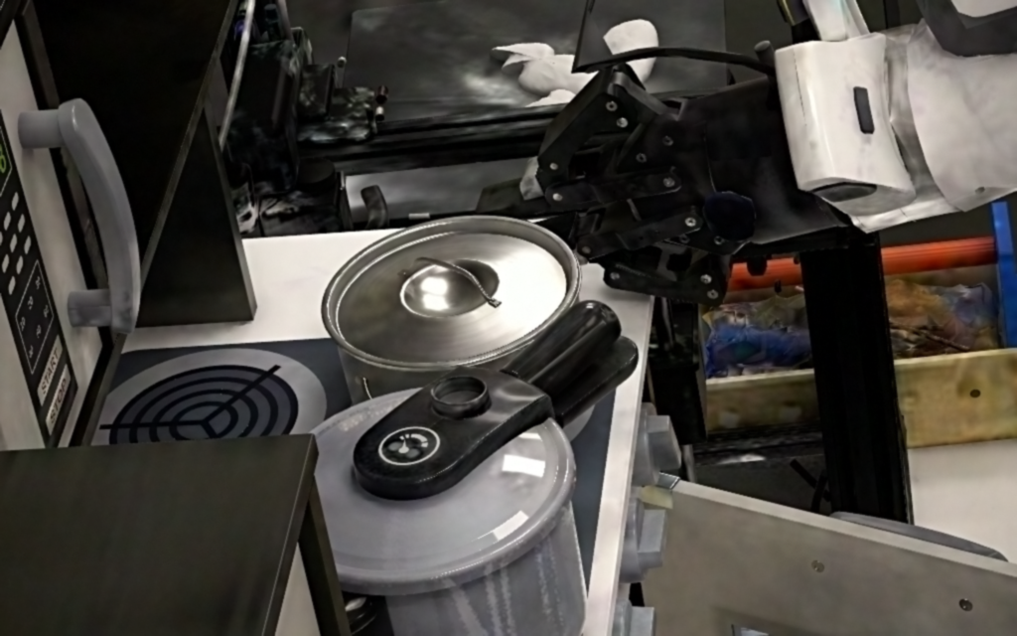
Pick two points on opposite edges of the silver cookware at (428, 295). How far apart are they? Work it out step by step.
True span ≈ 12.0 cm
Edges: (321, 317), (578, 266)
Apparent span = sqrt((578 - 321)^2 + (317 - 266)^2) = 262 px
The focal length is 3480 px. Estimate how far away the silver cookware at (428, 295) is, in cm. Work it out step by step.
Distance = focal length * true span / apparent span = 3480 * 12.0 / 262 = 159.4 cm
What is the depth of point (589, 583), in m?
1.50
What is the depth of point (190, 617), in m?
0.94
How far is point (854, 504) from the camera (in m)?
1.90
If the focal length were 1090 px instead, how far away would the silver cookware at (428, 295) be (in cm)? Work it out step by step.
Distance = focal length * true span / apparent span = 1090 * 12.0 / 262 = 49.9 cm
